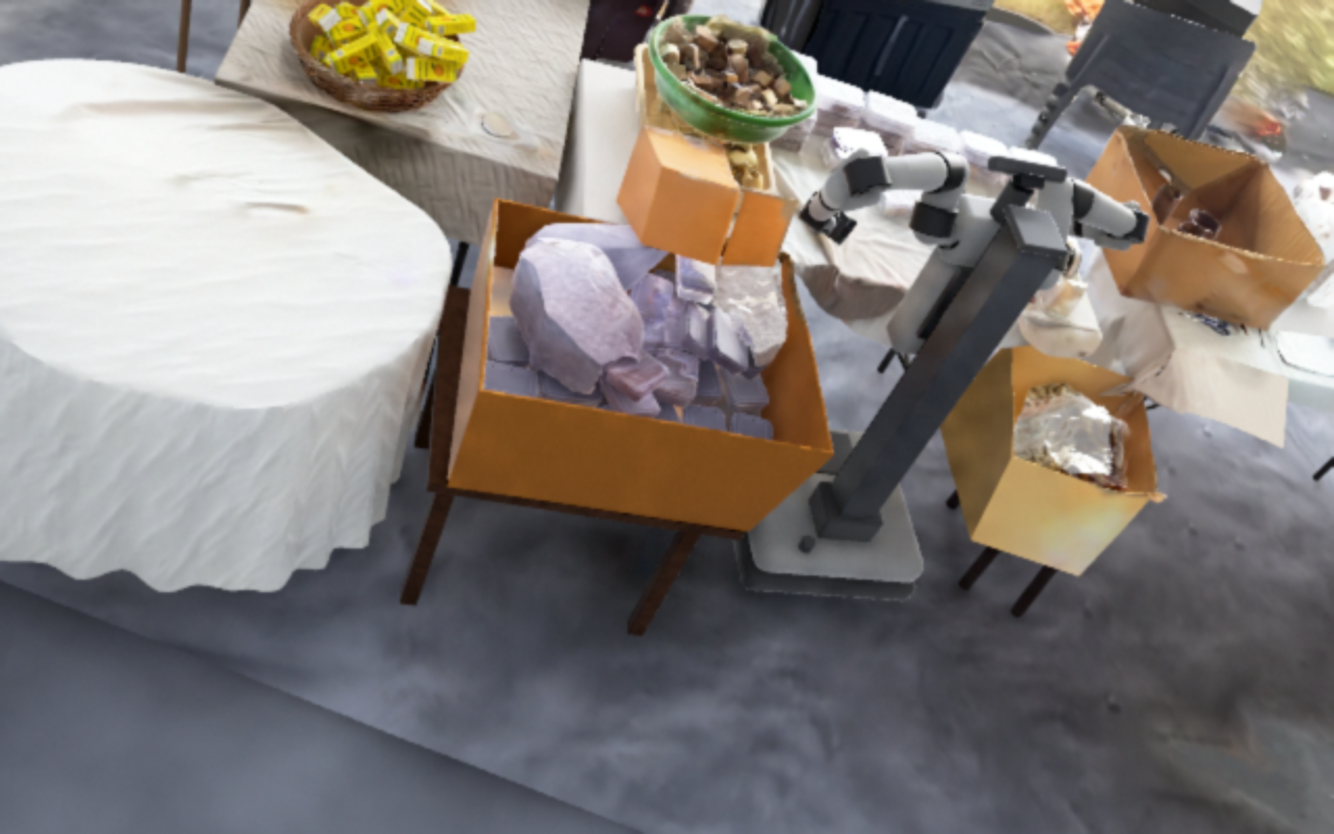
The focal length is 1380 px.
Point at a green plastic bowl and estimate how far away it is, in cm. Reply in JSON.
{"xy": [801, 84], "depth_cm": 335.9}
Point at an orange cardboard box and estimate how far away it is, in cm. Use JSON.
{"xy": [676, 213], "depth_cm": 293.8}
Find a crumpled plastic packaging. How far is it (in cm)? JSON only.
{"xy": [755, 334], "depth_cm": 306.4}
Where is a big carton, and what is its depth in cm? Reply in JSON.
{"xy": [582, 453], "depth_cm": 278.0}
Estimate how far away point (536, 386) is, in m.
2.896
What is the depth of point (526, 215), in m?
3.069
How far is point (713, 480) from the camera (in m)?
2.869
